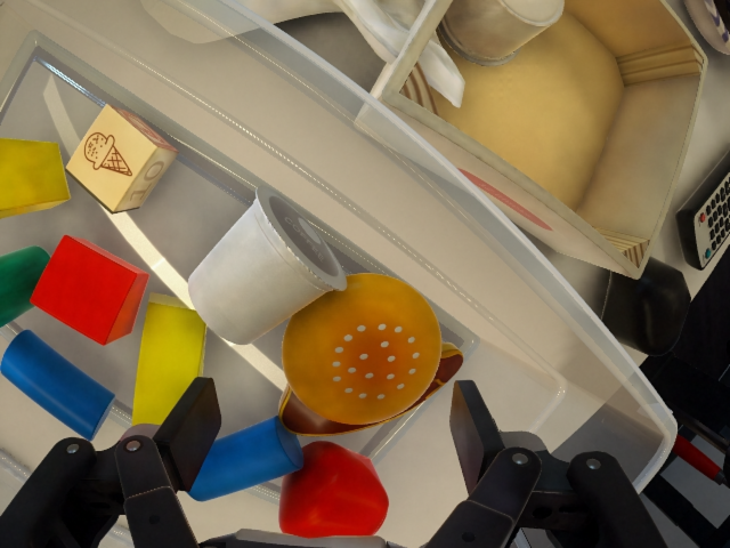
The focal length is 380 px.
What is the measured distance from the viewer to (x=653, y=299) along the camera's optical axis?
0.537ft

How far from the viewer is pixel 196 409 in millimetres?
106

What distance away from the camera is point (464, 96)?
0.16 metres

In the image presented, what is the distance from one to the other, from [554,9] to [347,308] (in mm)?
150

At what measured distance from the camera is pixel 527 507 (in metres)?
0.07

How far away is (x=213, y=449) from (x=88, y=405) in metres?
0.07

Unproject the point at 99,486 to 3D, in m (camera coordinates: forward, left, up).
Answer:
(0.071, 0.069, -0.055)

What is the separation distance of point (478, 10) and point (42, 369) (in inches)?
9.85

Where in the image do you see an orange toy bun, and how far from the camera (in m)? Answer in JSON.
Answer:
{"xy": [333, 355], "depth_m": 0.146}

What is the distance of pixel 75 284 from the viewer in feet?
0.40

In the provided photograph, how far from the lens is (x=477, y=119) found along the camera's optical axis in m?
0.16

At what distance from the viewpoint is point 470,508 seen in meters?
0.06

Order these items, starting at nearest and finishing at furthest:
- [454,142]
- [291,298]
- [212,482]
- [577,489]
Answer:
1. [577,489]
2. [454,142]
3. [291,298]
4. [212,482]

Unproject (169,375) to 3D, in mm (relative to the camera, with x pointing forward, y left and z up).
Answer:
(152, 89, -46)

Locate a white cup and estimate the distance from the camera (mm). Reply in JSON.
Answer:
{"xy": [267, 279], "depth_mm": 122}

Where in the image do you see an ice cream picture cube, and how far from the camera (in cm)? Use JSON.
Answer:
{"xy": [116, 163], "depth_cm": 11.5}

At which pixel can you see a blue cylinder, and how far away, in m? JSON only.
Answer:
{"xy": [260, 441], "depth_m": 0.158}

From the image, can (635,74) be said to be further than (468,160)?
Yes

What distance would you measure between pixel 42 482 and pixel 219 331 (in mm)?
82

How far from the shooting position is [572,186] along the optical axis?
0.18m

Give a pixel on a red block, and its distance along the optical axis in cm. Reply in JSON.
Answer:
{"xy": [89, 295], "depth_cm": 12.2}

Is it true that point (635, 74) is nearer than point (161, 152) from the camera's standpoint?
No
